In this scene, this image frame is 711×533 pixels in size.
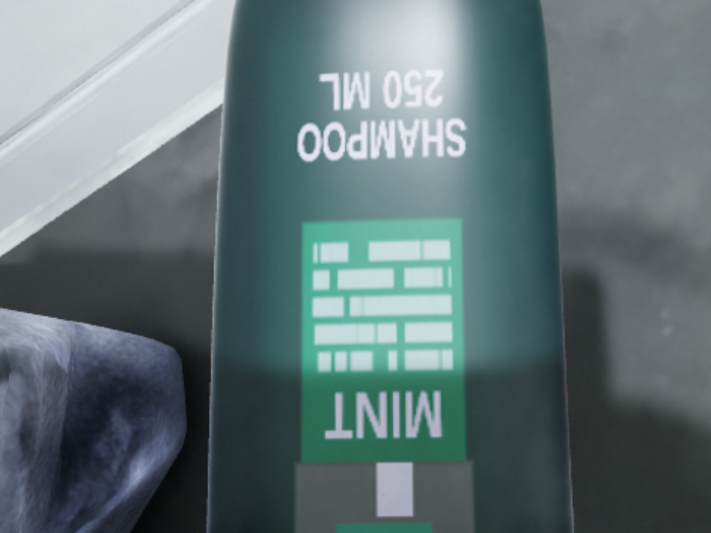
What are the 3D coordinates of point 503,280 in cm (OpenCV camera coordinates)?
(1.9, 0.2, 11.2)

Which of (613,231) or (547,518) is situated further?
(613,231)

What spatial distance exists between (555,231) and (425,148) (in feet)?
0.067

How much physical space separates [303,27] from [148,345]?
0.452ft

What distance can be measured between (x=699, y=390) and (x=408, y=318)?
4.11 inches

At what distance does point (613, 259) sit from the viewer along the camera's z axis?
0.203m

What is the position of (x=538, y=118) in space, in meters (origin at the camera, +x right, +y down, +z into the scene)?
(0.024, -0.020, 0.117)

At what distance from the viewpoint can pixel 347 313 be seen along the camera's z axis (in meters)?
0.112

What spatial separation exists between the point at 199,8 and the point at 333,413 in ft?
0.500

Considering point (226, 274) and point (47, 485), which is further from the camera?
point (47, 485)

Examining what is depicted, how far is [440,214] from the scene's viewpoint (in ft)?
0.372

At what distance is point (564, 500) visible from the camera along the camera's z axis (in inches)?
4.32

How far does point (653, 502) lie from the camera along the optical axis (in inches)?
7.42

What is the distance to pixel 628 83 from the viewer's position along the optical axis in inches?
8.24

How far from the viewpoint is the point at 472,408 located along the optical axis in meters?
0.109

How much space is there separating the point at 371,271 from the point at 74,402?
0.127 metres

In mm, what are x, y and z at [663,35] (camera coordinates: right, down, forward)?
(72, -54, 208)

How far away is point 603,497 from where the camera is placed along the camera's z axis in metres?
0.193

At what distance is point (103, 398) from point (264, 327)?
11.9cm

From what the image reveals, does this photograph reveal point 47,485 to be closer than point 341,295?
No

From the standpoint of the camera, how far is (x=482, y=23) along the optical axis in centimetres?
11.7
